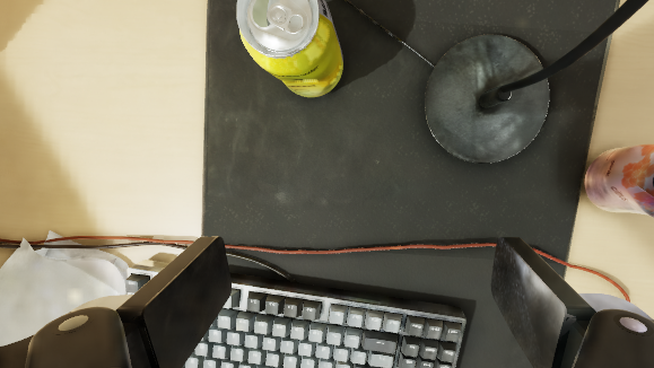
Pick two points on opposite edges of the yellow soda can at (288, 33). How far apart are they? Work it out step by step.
Physical size ≈ 6.2 cm
Edges: (246, 48), (331, 19)
Apparent size = √((331 − 246)² + (48 − 19)²) = 90 px
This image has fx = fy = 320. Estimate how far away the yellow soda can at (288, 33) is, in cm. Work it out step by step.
Depth = focal length × physical size / apparent size = 320 × 6.2 / 90 = 22.0 cm
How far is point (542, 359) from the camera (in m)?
0.074
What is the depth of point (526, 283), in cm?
8.0
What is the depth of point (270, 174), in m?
0.339
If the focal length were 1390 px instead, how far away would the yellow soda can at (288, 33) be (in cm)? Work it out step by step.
Depth = focal length × physical size / apparent size = 1390 × 6.2 / 90 = 95.8 cm
